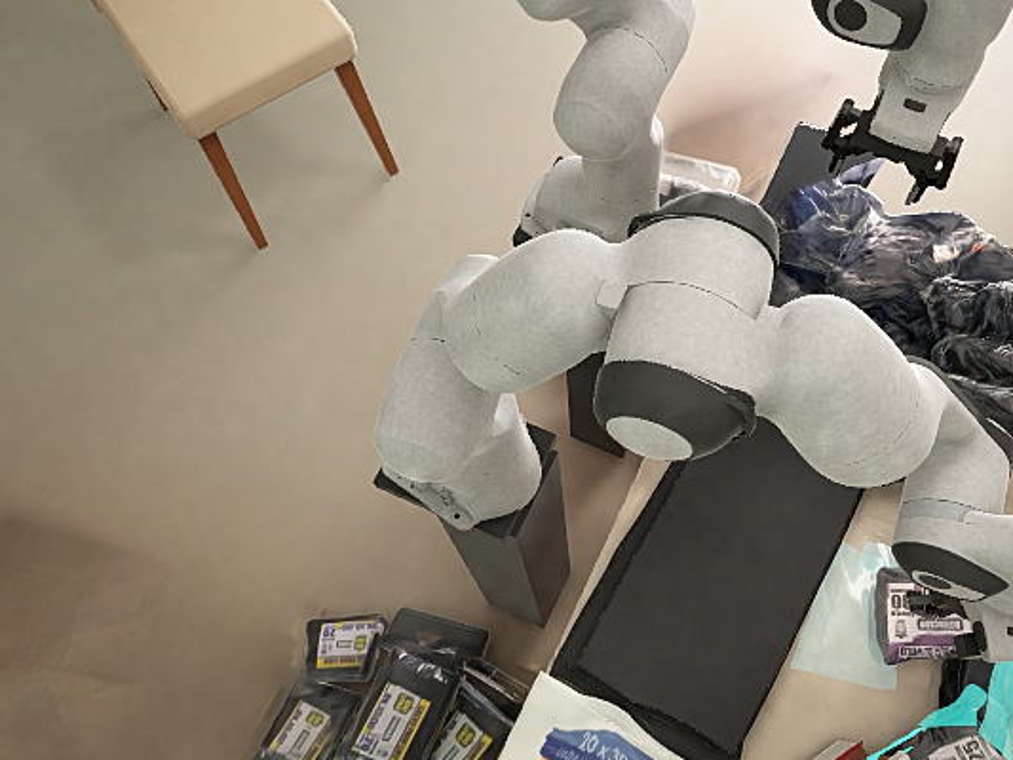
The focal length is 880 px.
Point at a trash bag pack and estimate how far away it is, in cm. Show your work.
Location: (396, 740)
Opposite edges: (363, 704), (436, 736)
Apparent span = sqrt((436 - 363)^2 + (736 - 704)^2) = 80 px
Real span ≈ 15.6 cm
Depth = focal length * real span / apparent span = 880 * 15.6 / 80 = 171.6 cm
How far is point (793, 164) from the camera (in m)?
1.220
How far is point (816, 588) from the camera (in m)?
1.175
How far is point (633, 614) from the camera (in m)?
1.155
